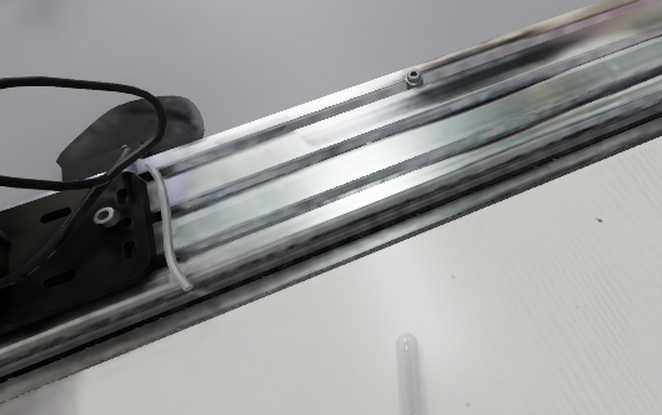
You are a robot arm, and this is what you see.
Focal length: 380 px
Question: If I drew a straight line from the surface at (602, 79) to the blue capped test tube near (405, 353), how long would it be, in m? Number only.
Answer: 0.214

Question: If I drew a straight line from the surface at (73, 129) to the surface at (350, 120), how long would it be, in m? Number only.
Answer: 0.200

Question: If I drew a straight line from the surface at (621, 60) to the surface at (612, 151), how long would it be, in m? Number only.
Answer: 0.061

